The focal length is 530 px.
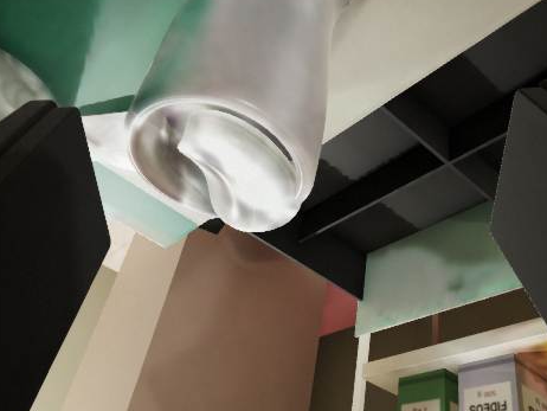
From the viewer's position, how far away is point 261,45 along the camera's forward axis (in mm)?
157

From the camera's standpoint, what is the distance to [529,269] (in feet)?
0.218

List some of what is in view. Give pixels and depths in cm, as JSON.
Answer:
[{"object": "silver-white cylinder", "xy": [225, 72], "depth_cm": 14.5}]

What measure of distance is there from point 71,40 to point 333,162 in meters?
0.243

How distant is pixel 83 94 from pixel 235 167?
0.186 meters

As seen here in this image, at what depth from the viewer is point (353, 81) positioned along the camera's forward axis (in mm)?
260

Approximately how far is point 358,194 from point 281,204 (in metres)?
0.299

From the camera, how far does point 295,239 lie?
1.628 feet

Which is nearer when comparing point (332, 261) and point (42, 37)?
point (42, 37)

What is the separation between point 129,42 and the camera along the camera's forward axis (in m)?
0.270

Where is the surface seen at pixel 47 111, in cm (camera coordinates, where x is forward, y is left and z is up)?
(6.9, 2.9, 1.2)

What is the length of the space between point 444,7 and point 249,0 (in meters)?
0.097

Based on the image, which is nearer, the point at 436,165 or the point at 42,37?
the point at 42,37

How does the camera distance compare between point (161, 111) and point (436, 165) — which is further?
point (436, 165)

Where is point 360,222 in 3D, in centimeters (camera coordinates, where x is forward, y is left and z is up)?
(51.5, -8.4, -1.6)

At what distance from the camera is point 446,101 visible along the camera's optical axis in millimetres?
385

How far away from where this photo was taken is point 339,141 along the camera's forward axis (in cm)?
43.6

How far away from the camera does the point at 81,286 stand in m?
0.070
